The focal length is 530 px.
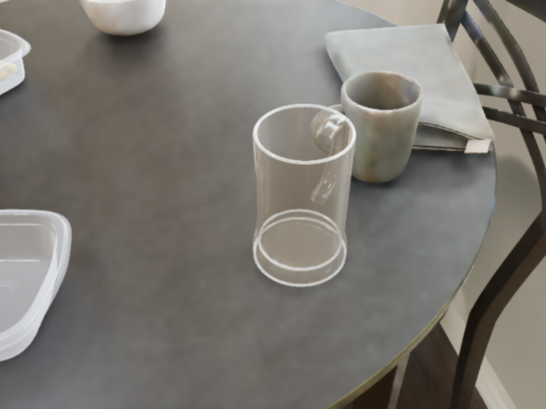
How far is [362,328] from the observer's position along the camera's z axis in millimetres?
492

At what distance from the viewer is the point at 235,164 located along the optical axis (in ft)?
2.208

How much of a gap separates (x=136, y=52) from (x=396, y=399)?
0.693m

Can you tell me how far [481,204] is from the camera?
61.2cm

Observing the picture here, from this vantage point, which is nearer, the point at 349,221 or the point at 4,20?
the point at 349,221

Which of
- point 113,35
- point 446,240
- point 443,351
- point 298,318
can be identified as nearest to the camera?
point 298,318

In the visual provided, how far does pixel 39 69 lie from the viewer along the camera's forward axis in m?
0.866

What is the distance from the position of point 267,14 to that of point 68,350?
2.424ft

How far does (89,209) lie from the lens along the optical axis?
2.018ft

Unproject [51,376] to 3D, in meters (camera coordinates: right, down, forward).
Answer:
(-0.193, 0.150, 0.459)

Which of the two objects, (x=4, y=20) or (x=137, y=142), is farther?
(x=4, y=20)

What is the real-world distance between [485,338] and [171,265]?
23.85 inches

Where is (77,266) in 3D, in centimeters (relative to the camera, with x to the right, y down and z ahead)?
(-20.4, 6.5, 55.1)

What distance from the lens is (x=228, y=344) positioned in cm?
48.0

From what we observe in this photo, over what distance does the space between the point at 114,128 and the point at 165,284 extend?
0.980 feet

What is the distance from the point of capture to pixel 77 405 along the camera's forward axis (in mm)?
439

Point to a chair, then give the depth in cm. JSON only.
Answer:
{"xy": [502, 292], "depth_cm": 81.9}

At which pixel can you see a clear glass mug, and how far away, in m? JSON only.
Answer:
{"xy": [293, 172], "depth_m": 0.434}

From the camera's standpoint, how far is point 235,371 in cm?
46.0
